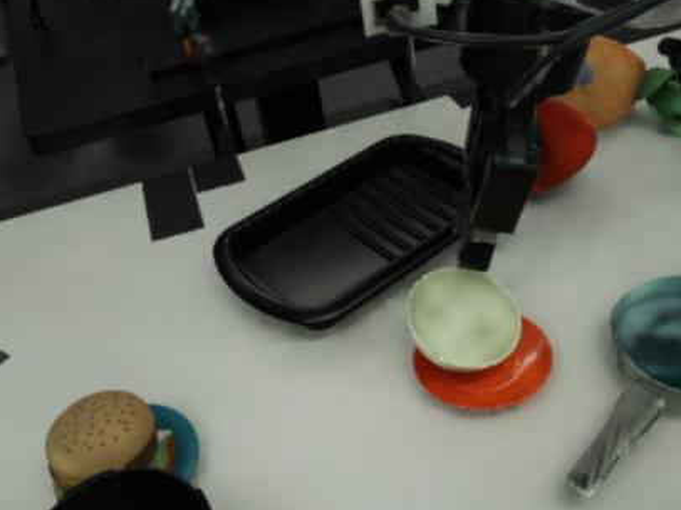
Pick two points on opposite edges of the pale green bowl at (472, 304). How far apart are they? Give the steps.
Actual span ≈ 8.0 cm
Edges: (408, 319), (521, 319)
Span in the image = 521 − 408 = 113 px
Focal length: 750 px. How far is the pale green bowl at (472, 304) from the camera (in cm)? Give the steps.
Depth = focal length × actual span / span in the image = 750 × 8.0 / 113 = 53.1 cm
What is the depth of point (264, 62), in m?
0.79
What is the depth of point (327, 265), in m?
0.64
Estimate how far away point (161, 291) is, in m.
0.65
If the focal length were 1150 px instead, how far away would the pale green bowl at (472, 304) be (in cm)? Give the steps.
Depth = focal length × actual span / span in the image = 1150 × 8.0 / 113 = 81.4 cm
